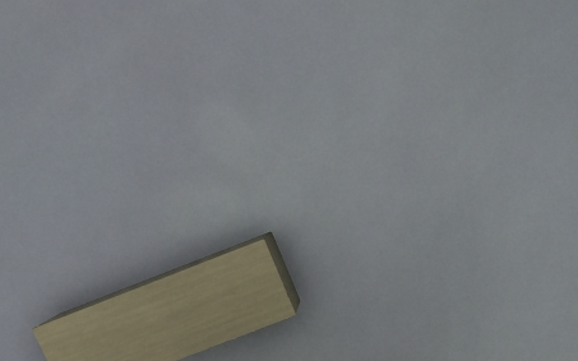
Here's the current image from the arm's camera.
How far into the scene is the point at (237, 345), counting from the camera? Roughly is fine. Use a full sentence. From where the picture was taken, the point at (237, 345) is about 7 inches away.
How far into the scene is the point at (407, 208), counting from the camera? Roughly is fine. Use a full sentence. From where the picture was taken, the point at (407, 208) is about 7 inches away.
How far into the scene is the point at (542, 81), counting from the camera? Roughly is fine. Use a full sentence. From where the picture was taken, the point at (542, 81) is about 6 inches away.
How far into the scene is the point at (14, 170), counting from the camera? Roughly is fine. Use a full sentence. From where the picture was taken, the point at (14, 170) is about 7 inches away.
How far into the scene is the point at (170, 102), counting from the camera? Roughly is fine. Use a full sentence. From where the picture was taken, the point at (170, 102) is about 7 inches away.
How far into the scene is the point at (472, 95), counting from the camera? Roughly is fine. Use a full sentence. From where the picture was taken, the point at (472, 95) is about 6 inches away.
